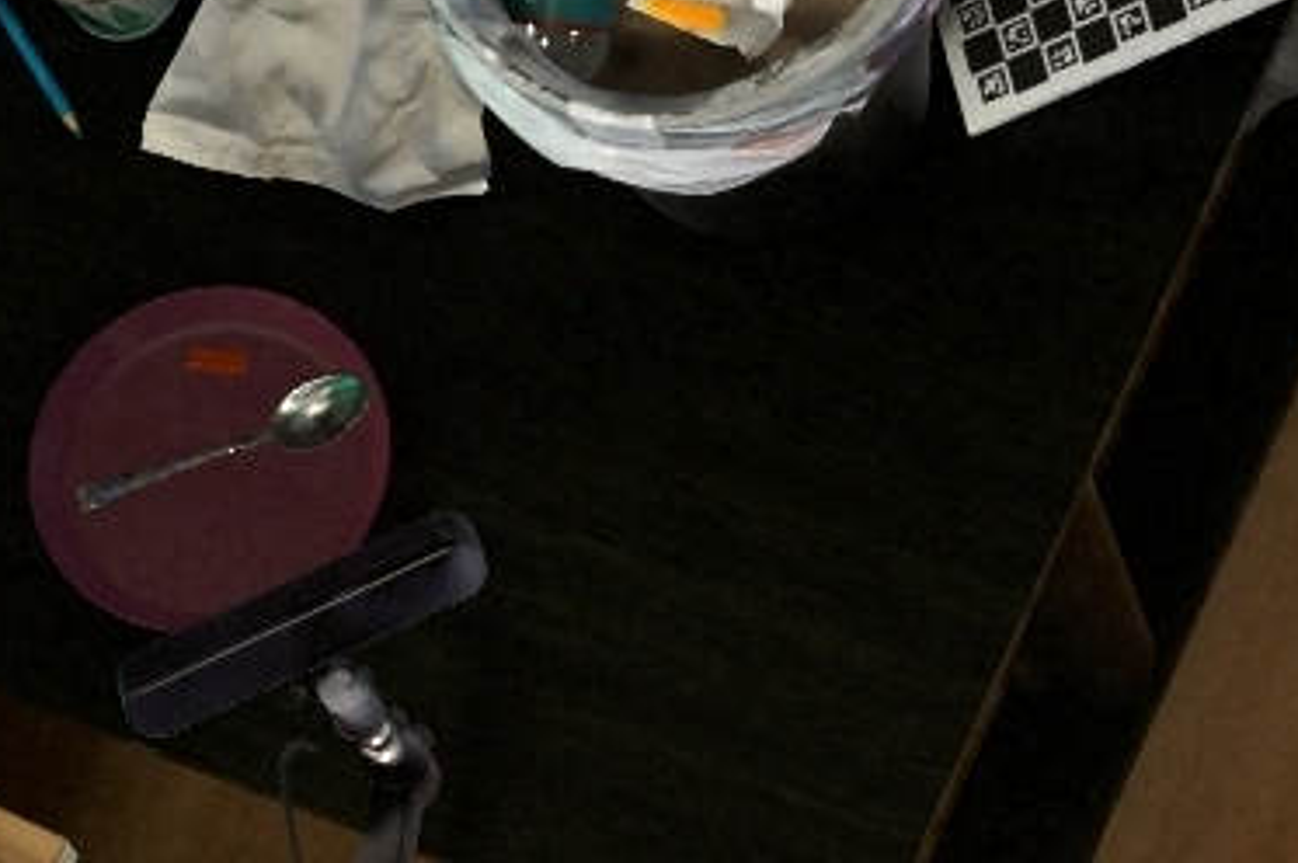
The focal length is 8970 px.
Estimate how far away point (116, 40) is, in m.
4.655
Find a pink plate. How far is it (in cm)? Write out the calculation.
Position in the image: (168, 412)
Endpoints: (37, 525), (371, 370)
Apparent size = sqrt((371 - 37)^2 + (525 - 370)^2) = 368 px
True size ≈ 18.6 cm
Distance = focal length * true size / apparent size = 8970 * 18.6 / 368 = 453.4 cm
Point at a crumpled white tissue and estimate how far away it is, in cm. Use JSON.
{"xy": [318, 60], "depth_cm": 461.9}
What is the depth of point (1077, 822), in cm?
515.4
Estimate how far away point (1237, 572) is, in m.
5.230
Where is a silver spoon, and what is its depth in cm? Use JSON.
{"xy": [297, 426], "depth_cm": 455.1}
